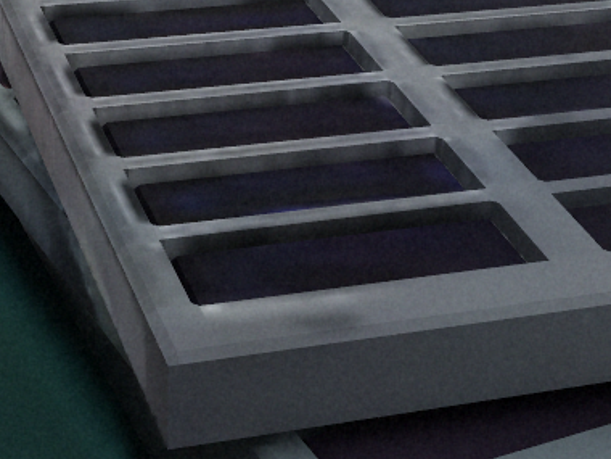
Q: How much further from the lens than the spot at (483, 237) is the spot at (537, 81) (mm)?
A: 70 mm
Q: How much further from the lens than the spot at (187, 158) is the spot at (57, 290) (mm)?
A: 112 mm
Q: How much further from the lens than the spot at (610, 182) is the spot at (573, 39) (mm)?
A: 76 mm
